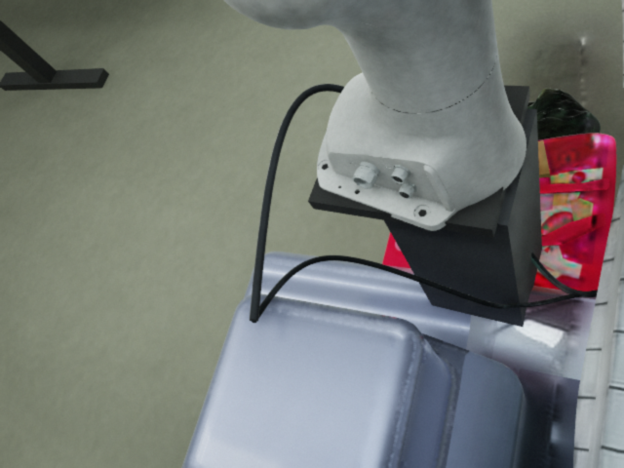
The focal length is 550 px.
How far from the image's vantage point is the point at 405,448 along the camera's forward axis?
0.480 meters

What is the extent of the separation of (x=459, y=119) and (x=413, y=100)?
0.048 m

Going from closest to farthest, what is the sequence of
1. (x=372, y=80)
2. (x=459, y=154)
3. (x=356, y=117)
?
(x=372, y=80) → (x=459, y=154) → (x=356, y=117)

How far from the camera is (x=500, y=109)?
0.482 metres

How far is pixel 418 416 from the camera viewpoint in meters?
0.513

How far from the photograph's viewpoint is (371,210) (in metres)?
0.581

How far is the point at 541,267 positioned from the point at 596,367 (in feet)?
0.923

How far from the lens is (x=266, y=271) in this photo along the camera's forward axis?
1022 millimetres

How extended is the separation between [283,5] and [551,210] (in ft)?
2.538

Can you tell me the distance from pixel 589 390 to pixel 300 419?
270 mm

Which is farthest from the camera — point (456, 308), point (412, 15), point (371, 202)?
point (456, 308)

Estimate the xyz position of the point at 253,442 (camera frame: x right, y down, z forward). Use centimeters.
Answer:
(-5.3, 19.1, 50.4)

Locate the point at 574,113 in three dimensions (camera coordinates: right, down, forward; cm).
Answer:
(55.2, -25.3, 115.3)

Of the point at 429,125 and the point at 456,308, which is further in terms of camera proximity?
the point at 456,308

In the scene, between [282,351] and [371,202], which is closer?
[282,351]

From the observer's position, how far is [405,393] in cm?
48.5

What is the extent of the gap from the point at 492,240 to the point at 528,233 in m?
0.145

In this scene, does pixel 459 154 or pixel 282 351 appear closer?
pixel 459 154

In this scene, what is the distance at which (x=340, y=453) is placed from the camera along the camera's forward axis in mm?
471

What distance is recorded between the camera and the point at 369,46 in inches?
15.11

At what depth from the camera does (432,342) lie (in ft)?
2.103

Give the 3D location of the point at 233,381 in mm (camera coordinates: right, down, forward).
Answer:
(-77, 145, 538)

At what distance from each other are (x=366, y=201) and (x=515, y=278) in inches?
8.55
